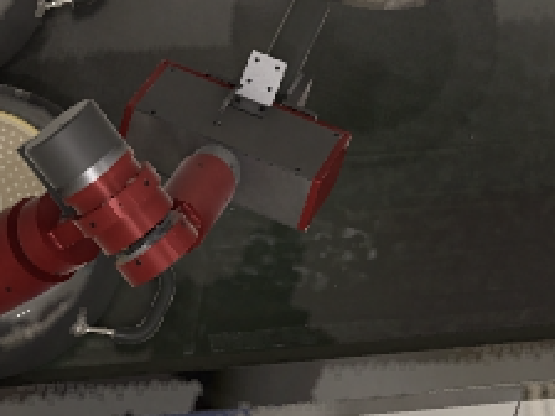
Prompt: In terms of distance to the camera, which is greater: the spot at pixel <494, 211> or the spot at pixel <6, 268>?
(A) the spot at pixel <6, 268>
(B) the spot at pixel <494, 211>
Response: B

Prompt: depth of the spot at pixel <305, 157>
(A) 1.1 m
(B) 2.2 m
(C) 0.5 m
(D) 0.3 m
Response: B

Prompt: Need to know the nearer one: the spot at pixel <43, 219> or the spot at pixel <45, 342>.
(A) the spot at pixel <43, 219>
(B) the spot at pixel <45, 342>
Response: A

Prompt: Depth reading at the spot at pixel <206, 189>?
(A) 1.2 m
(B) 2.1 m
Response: B

